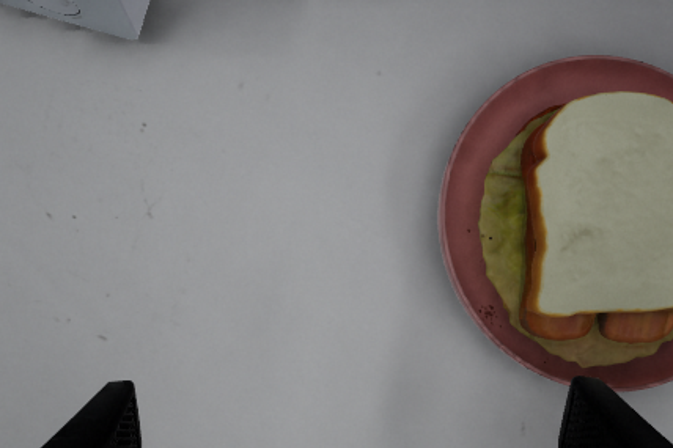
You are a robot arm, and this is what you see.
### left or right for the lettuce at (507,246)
It's right for the lettuce at (507,246).

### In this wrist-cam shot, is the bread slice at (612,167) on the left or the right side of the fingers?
My answer: right.

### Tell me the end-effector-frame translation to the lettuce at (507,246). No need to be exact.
Measured from the fingertips in the gripper's frame, the lettuce at (507,246) lies 10 cm to the right, 8 cm down and 25 cm forward.

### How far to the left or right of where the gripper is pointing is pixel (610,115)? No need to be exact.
15 cm to the right, approximately.

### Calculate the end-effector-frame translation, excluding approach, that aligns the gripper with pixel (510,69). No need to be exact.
Shift it 11 cm to the right and 0 cm up.

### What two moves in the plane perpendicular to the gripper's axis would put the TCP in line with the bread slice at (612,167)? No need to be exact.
The sideways and vertical offset from the gripper's axis to the bread slice at (612,167) is 15 cm to the right and 3 cm down.

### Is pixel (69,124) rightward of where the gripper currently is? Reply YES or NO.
NO.

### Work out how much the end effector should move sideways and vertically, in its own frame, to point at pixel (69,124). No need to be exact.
The alignment correction needed for pixel (69,124) in the gripper's frame is 17 cm to the left and 2 cm down.

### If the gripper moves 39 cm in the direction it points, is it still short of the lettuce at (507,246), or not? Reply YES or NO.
NO.

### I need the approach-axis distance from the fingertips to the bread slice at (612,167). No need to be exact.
Around 25 cm to go.

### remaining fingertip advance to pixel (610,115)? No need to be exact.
Roughly 27 cm ahead of the tips.

